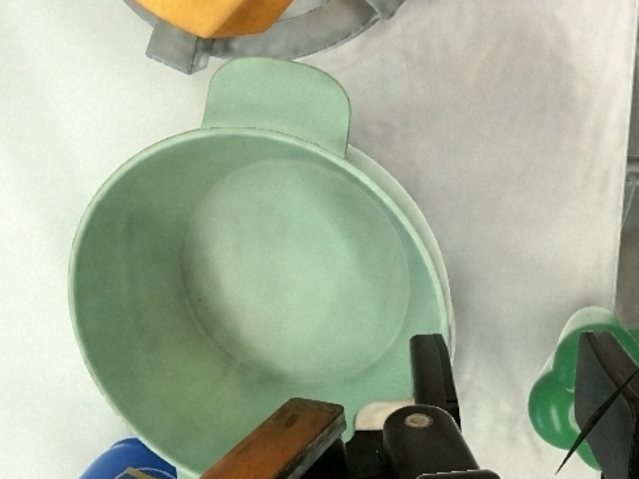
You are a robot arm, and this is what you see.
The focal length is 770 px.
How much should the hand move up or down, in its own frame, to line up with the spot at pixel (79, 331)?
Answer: down 2.0 centimeters
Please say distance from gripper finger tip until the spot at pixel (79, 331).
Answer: 13.9 centimeters
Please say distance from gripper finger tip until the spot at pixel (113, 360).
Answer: 14.1 centimeters
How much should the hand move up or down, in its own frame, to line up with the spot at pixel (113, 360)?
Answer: down 3.5 centimeters
